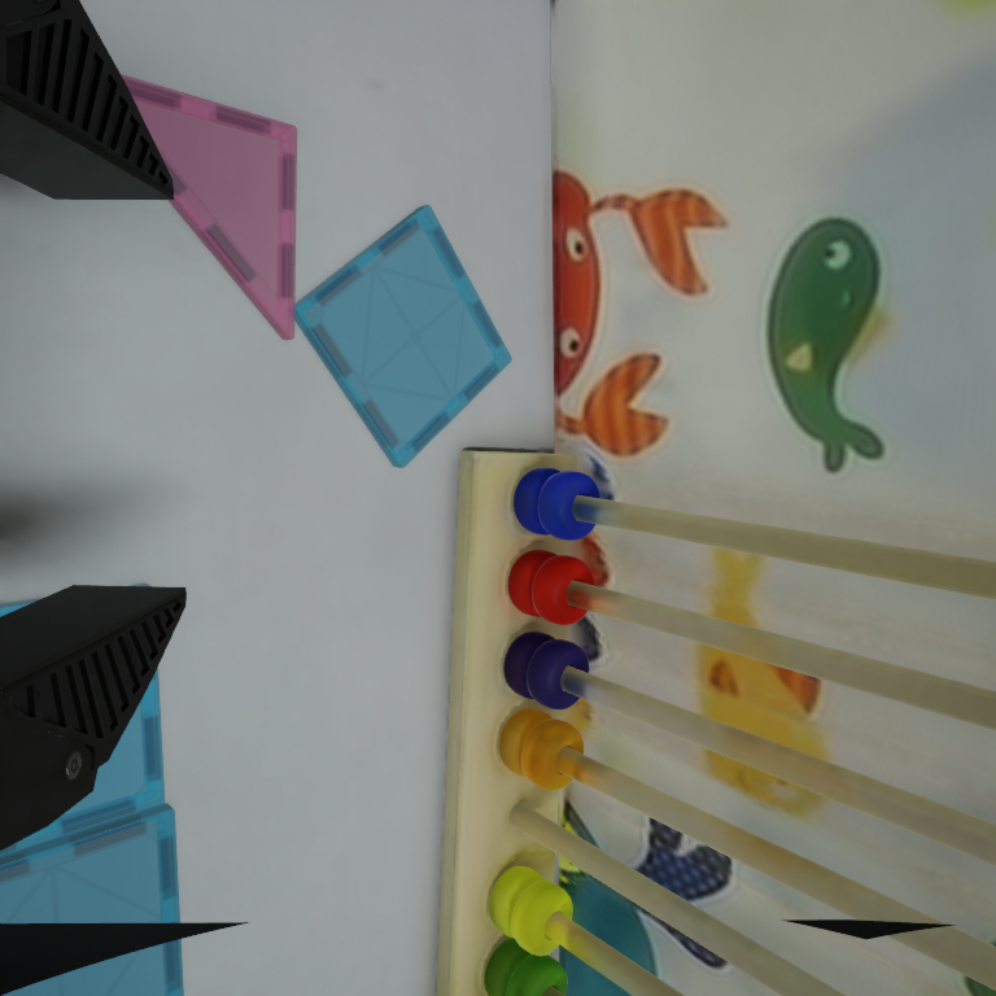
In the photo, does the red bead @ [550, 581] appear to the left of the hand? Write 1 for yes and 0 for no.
0
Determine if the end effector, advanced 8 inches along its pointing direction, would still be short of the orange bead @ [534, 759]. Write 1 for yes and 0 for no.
0
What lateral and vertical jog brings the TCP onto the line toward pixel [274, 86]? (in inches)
0.2 inches to the right / 4.3 inches up
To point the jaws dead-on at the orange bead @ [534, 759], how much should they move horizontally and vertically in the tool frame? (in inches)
3.8 inches to the right / 5.9 inches down
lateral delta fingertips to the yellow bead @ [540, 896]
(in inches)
3.9 inches to the right
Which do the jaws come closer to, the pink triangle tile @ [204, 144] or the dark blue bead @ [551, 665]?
the pink triangle tile
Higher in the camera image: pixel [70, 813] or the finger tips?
the finger tips
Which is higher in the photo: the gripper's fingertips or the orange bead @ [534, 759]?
the gripper's fingertips
